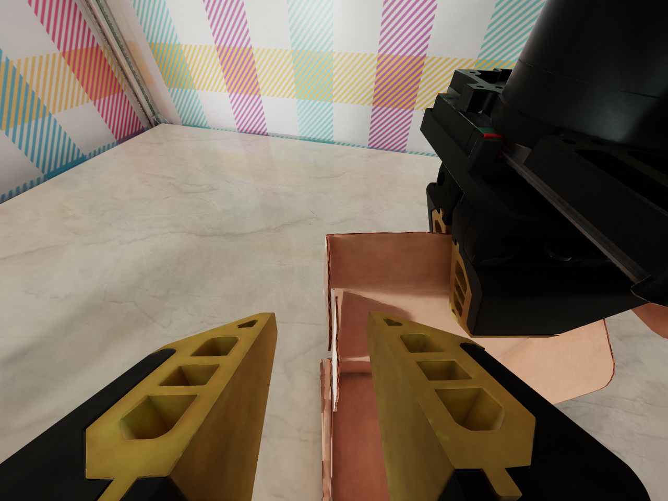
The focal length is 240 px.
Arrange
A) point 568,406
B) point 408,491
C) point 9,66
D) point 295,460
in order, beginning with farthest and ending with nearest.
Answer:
point 9,66 → point 568,406 → point 295,460 → point 408,491

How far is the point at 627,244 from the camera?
0.04 m

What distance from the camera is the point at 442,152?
86 millimetres

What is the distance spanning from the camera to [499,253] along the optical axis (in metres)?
0.07

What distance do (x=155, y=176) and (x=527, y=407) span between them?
595mm

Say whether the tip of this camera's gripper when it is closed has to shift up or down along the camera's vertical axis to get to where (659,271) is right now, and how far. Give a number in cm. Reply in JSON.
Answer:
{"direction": "up", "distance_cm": 2.6}

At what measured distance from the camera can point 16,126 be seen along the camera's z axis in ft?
1.48

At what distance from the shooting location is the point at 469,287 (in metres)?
0.08

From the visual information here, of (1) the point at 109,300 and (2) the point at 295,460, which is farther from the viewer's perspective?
(1) the point at 109,300

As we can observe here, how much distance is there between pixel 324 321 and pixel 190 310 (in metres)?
0.15

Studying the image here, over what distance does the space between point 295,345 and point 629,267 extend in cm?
24.5

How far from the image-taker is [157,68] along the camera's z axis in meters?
0.58

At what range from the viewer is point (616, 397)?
0.22 metres

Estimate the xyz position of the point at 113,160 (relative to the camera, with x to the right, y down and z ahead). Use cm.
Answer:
(-46.5, -18.9, 50.9)

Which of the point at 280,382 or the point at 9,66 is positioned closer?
the point at 280,382

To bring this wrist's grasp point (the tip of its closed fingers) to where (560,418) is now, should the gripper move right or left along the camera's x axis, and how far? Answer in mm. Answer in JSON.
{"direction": "right", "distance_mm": 45}

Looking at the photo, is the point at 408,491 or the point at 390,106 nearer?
the point at 408,491

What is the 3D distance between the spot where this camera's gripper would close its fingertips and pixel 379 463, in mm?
162

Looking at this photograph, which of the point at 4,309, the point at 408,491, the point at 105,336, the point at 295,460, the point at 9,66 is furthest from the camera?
the point at 9,66

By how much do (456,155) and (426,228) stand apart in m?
0.31

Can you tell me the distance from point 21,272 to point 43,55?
46.1 centimetres

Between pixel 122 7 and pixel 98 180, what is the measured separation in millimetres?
388

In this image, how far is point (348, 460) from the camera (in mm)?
183

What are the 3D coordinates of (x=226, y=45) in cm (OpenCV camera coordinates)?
(-22.9, -43.5, 51.2)

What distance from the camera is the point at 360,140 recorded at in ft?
1.89

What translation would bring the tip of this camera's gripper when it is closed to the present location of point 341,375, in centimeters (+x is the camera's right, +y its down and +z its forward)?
(1.2, 8.7, 12.6)

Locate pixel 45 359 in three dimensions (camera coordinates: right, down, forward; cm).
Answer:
(-28.4, 10.8, 23.8)
